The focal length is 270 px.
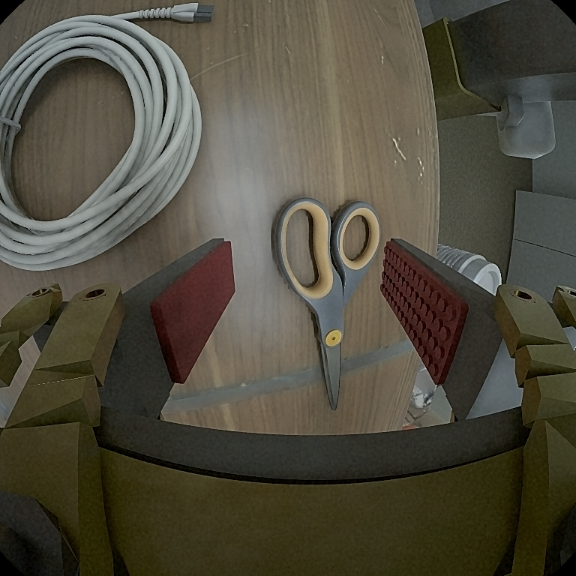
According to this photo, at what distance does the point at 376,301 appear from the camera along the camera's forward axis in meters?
0.227

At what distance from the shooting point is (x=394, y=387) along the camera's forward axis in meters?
0.278

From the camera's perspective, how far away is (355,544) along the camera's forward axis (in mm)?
12

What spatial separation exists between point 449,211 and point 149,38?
166.3 centimetres

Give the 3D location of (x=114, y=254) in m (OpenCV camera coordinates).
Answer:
(-0.112, -0.022, 0.148)

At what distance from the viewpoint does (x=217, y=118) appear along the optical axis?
0.143m

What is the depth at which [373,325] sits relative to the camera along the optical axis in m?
0.234

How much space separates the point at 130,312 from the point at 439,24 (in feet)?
1.671

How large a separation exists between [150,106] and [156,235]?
8.1cm

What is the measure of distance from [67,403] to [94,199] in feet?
0.434

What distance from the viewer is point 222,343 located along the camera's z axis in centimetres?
19.2

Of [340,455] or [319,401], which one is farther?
[319,401]

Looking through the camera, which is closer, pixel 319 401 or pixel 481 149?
pixel 319 401

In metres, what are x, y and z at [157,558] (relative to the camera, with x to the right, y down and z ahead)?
(-0.009, 0.018, 0.010)

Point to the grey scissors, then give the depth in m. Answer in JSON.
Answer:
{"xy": [334, 285], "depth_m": 0.191}

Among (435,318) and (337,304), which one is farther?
(337,304)

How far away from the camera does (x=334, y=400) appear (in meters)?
0.243

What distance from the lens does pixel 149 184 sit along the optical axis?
0.111m

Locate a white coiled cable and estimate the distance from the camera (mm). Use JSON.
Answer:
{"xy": [182, 133], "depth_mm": 105}
